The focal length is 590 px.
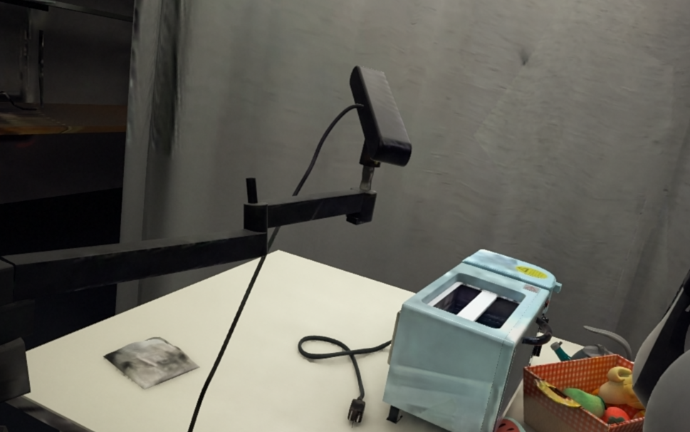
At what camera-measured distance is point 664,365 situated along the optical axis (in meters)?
0.554

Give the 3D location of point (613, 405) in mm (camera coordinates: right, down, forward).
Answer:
(495, 350, 1086)

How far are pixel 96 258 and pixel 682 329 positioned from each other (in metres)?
0.510

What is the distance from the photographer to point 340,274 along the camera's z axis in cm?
161.6

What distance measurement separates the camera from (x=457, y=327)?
880 millimetres

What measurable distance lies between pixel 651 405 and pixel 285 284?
3.984ft

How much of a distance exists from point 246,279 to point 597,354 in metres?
0.808

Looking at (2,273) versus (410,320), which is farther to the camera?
(410,320)

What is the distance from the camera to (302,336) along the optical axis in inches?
47.67

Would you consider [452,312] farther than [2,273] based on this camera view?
Yes

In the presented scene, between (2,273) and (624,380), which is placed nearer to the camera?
(2,273)

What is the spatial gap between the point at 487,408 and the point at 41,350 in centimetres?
73.6

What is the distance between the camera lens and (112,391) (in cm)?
91.6

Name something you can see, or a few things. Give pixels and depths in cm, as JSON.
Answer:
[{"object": "grey curved handle", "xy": [621, 341], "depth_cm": 116.0}, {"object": "flat grey square", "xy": [145, 359], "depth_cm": 98.9}, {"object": "black power plug", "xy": [354, 412], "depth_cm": 94.1}, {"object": "light blue toaster oven", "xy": [475, 376], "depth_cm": 87.7}]

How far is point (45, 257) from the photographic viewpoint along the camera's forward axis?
357mm

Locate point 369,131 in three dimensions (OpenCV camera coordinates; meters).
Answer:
(0.026, -0.088, 0.616)

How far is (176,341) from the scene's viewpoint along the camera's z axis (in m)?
1.102

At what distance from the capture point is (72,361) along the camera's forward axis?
97.6cm
